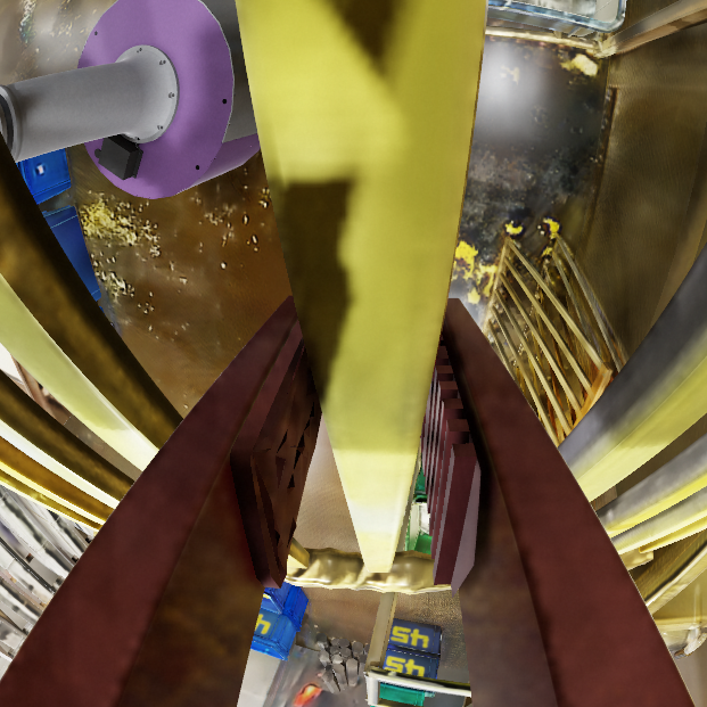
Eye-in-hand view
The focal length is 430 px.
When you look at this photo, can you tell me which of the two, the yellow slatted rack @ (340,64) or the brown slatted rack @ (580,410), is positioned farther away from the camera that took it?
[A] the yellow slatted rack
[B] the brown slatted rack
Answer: B
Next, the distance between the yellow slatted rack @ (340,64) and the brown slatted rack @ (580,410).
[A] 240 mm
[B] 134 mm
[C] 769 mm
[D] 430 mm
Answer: C
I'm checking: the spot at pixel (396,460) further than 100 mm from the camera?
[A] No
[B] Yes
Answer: A
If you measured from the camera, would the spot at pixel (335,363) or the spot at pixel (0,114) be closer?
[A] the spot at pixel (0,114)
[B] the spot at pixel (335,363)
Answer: B
